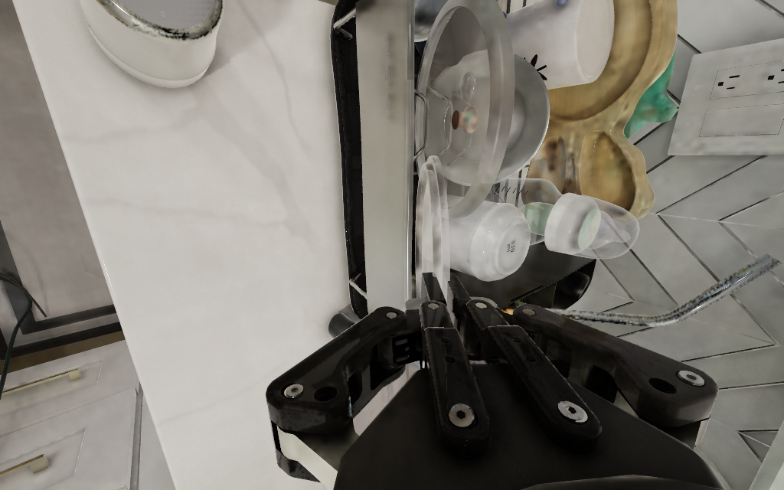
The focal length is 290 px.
(1) With respect to the gripper, is the dish rack near (393,285) located on the left or on the right?
Solution: left
(2) In gripper-forward terms, how far away is the dish rack near (393,285) from the tips, in inches? Number only.
Solution: 3.0
